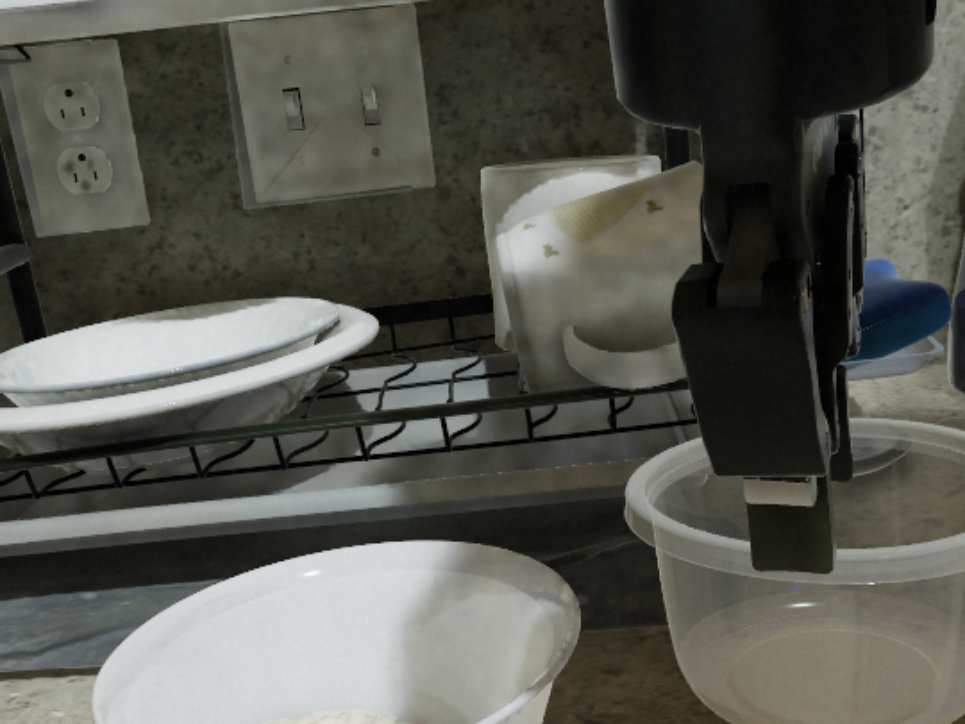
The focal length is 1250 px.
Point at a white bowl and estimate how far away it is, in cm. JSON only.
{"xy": [347, 649], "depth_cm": 44.2}
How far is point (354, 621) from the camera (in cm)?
44.3
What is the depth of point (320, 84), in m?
0.769
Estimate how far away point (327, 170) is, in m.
0.784
